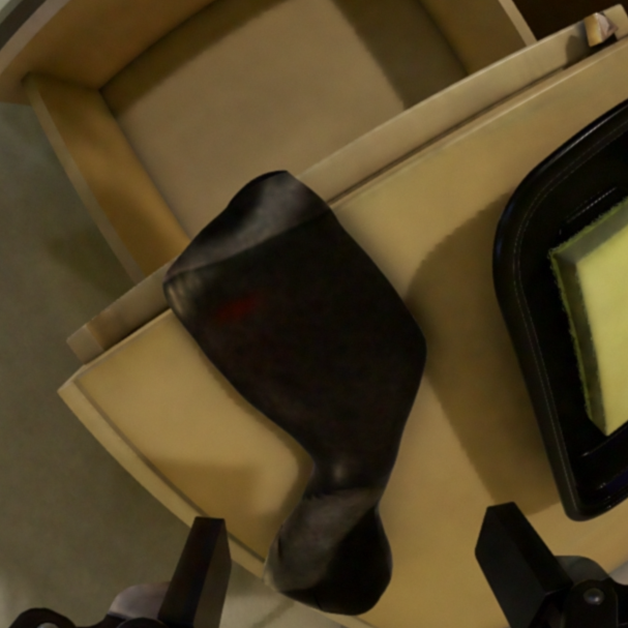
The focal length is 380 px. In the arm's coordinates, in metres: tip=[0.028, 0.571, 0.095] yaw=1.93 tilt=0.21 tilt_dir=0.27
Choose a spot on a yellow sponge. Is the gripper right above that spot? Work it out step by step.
Yellow sponge: at (616, 340)
Going straight down, the gripper lands at: (347, 438)
Offset right in the picture ≈ 0.126 m
Offset up in the picture ≈ 0.031 m
Picture right, in the arm's axes = (cos(yaw), sin(yaw)) = (cos(1.93), sin(1.93)) = (-0.352, 0.936)
Picture up, in the arm's axes = (-sin(yaw), cos(yaw)) = (-0.936, -0.352)
Move = offset right · picture right + offset up · picture up = 0.126 · (-0.352, 0.936) + 0.031 · (-0.936, -0.352) = (-0.073, 0.107) m
Target = tip + move = (0.028, 0.571) + (-0.073, 0.107) = (-0.045, 0.678) m
Length of the move = √((-0.073)² + 0.107²) = 0.130 m
Lined up (within 0.02 m)? 0.130 ≥ 0.02, so no
